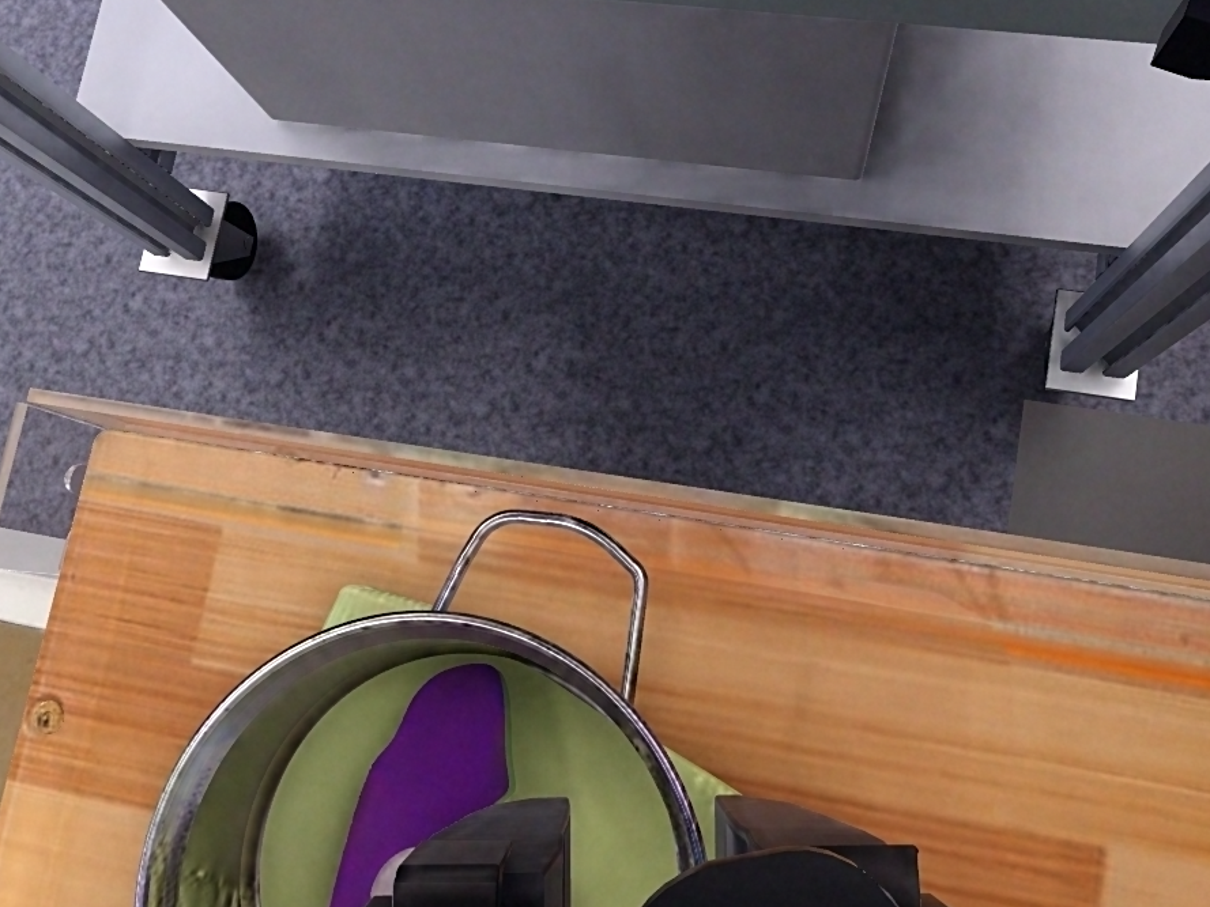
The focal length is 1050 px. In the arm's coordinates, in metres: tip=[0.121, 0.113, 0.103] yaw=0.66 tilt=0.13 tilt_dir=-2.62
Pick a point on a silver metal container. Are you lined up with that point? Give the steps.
Silver metal container: pixel (225, 790)
Spot straight below the gripper: (664, 828)
Gap right in the picture ≈ -0.076 m
Gap up in the picture ≈ 0.007 m
Picture right, in the arm's axes = (cos(yaw), sin(yaw)) = (cos(0.66), sin(0.66)) = (0.790, 0.613)
Picture up, in the arm's axes = (-sin(yaw), cos(yaw)) = (-0.613, 0.790)
Move = gap right * picture right + gap up * picture up = -0.076 * (0.790, 0.613) + 0.007 * (-0.613, 0.790) = (-0.064, -0.041) m
Target = tip + move = (0.121, 0.113) + (-0.064, -0.041) = (0.057, 0.072) m
Distance to move = sqrt((-0.064)^2 + (-0.041)^2) = 0.076 m
Lined up (within 0.02 m)? 0.076 >= 0.02, so no
